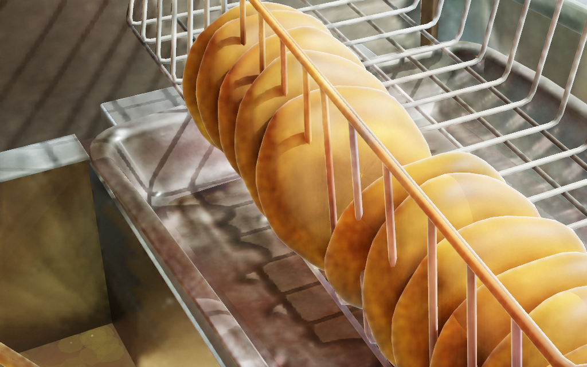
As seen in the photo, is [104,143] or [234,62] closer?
[234,62]

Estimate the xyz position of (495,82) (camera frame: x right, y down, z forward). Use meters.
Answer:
(0.125, -0.062, 0.638)

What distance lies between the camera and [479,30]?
1.018 m

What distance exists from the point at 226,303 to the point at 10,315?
0.259 metres

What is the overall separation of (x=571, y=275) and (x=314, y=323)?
17.9 centimetres

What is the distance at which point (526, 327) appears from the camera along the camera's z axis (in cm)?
30.2

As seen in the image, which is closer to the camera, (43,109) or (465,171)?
(465,171)

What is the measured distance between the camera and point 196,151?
627 mm

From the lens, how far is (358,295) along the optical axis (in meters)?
0.451

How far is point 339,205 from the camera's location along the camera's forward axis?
467 millimetres

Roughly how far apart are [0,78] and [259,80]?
12.87 inches

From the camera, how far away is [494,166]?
0.639 meters

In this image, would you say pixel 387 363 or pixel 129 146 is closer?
pixel 387 363

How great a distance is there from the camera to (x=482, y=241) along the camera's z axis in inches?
15.23

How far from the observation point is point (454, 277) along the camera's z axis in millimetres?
382

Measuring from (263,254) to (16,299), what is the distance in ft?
0.795

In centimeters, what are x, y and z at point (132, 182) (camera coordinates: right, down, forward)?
(-9.4, -0.1, 60.0)

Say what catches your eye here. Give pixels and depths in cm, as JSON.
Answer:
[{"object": "wire basket", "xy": [485, 277], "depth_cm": 32.1}]
